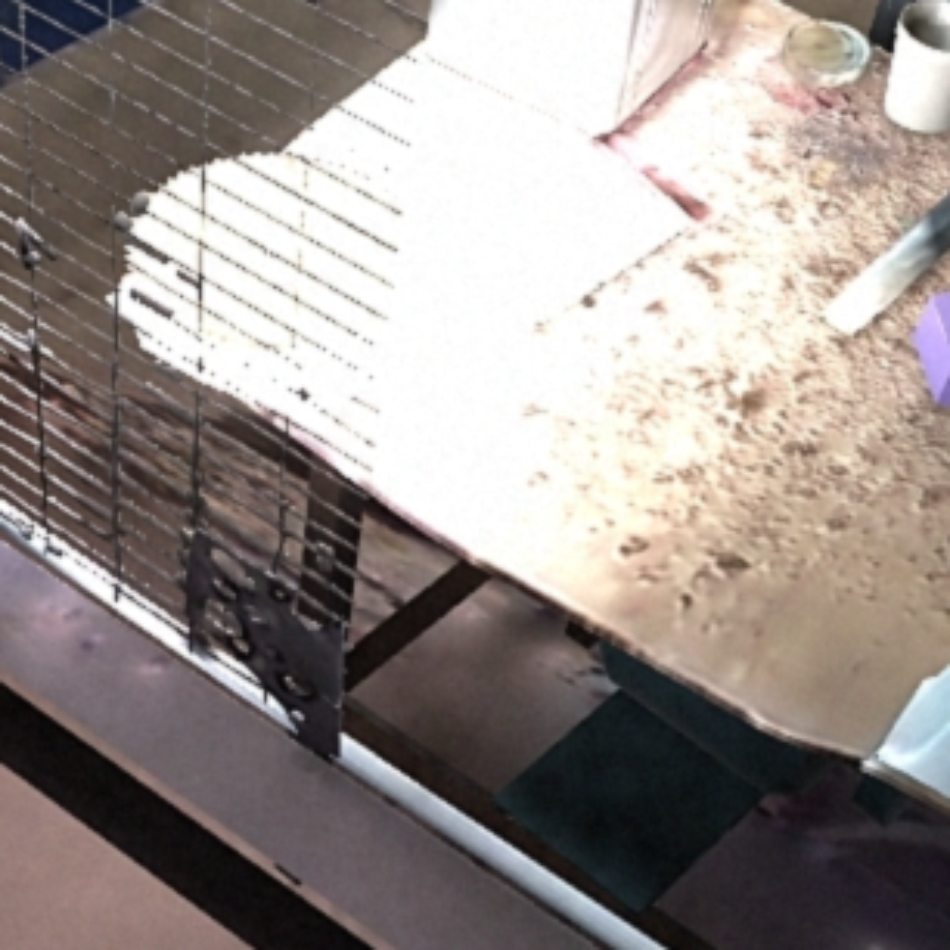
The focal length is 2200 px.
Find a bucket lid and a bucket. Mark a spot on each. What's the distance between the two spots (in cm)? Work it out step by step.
Bucket lid: at (833, 54), depth ≈ 242.4 cm
Bucket: at (936, 54), depth ≈ 227.8 cm
Difference across the image ≈ 7.8 cm
Depth difference = 242.4 − 227.8 = 14.6 cm
Distance = √(difference across the image² + depth difference²) = √(7.8² + 14.6²) = 16.6 cm
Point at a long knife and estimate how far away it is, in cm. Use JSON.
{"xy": [917, 256], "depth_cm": 223.5}
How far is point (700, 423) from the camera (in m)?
2.091
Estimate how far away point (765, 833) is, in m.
2.942
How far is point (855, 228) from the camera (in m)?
2.272
